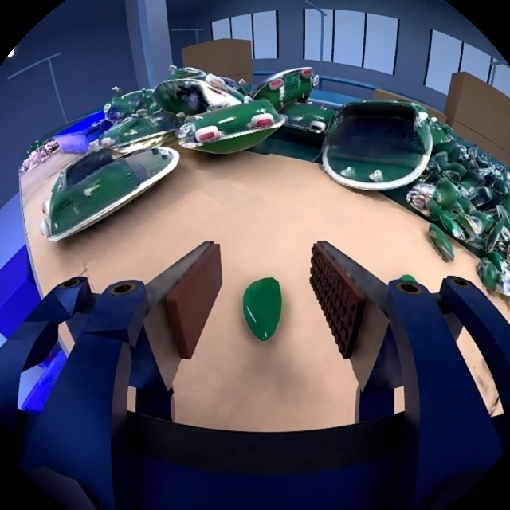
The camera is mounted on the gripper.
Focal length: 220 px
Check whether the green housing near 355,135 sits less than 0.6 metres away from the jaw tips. Yes
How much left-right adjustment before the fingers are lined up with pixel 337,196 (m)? Roughly 0.072 metres right for pixel 337,196.
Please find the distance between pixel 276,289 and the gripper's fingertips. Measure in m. Looks like 0.032 metres.
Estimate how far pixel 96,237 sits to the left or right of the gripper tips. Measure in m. Best guess: 0.167 metres left.
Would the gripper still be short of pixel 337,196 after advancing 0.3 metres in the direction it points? No
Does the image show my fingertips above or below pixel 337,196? The fingertips appear below pixel 337,196 in the image.
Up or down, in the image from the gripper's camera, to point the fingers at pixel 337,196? Up, toward pixel 337,196.
